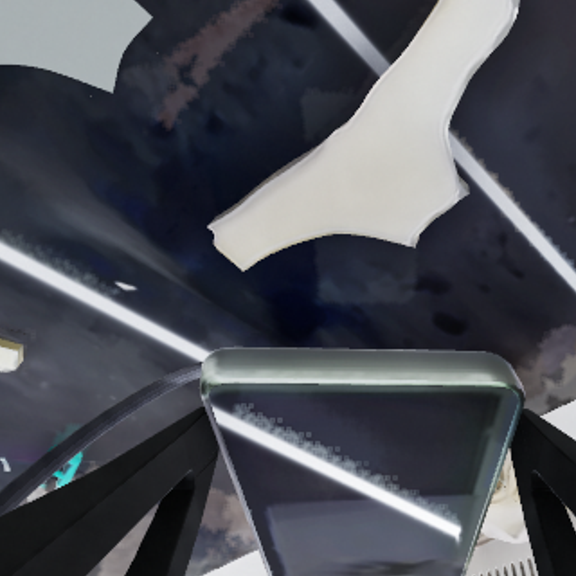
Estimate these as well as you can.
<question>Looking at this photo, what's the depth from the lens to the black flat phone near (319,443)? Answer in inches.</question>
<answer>It's roughly 4.5 in from the lens.</answer>
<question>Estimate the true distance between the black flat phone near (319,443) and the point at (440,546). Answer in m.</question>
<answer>0.072 m</answer>
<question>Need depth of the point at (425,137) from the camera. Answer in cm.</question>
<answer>I'd estimate 15.6 cm.</answer>
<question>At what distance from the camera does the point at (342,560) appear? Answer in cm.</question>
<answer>The camera is 16.0 cm from the point at (342,560).</answer>
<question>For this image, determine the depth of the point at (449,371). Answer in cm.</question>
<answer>Somewhere near 9.4 cm.</answer>
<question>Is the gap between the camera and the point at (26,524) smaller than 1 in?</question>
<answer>nope</answer>
